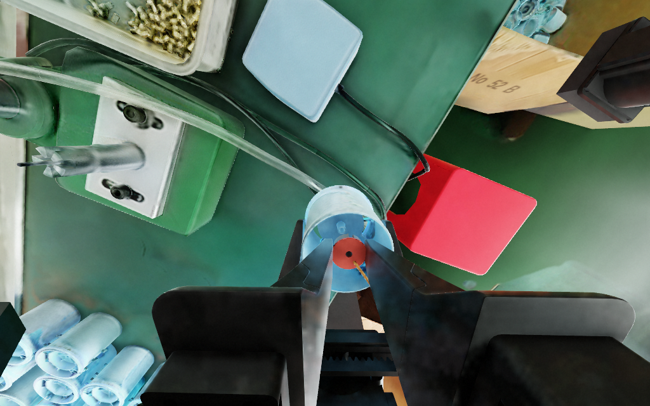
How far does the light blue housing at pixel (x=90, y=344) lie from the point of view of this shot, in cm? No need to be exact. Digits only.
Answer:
26
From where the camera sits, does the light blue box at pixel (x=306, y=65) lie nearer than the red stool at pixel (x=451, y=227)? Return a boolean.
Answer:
True
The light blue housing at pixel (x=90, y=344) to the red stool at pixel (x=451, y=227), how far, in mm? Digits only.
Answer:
716
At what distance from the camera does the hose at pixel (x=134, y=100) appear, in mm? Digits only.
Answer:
143
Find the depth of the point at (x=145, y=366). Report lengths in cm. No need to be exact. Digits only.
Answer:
30
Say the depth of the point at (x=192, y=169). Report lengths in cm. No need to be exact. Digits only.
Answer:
18
